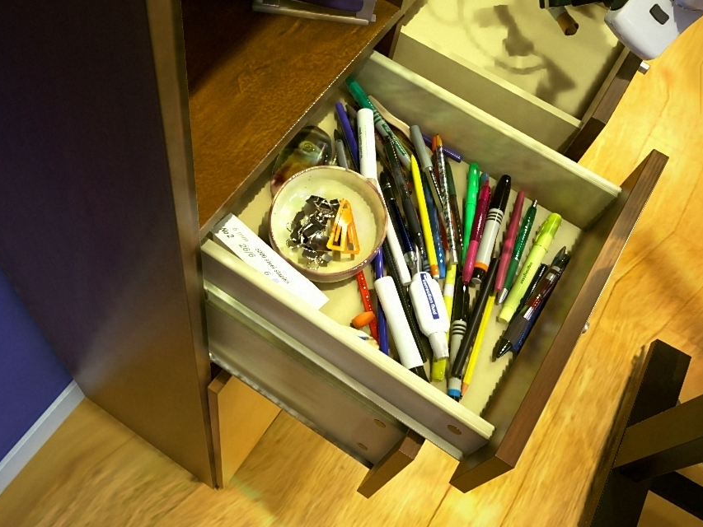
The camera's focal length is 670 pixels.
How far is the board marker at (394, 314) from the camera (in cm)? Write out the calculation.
Physical size ≈ 8.8 cm
Edge pixels: (381, 278), (413, 367)
Size in the image = √((413 - 381)² + (367 - 278)²) = 95 px
Distance = focal length × physical size / size in the image = 670 × 8.8 / 95 = 62.1 cm
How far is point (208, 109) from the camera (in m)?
0.593
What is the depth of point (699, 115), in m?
2.163
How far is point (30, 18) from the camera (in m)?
0.384
